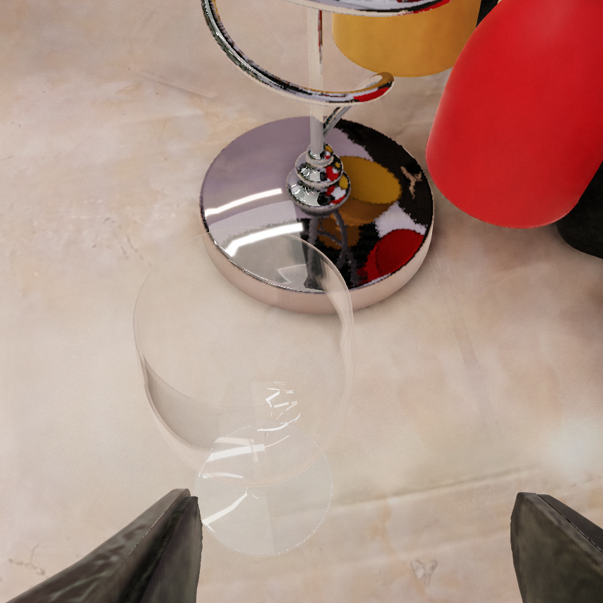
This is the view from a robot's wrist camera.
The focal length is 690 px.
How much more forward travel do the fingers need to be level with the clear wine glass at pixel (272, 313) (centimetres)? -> 12.6cm
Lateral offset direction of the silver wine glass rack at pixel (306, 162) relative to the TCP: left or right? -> left
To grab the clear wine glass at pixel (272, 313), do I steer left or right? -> left
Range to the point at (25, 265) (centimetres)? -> 39.7cm
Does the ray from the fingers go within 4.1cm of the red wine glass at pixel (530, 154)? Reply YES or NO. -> NO
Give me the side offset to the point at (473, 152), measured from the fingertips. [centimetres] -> right by 5.5cm
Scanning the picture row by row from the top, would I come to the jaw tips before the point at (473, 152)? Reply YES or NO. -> NO
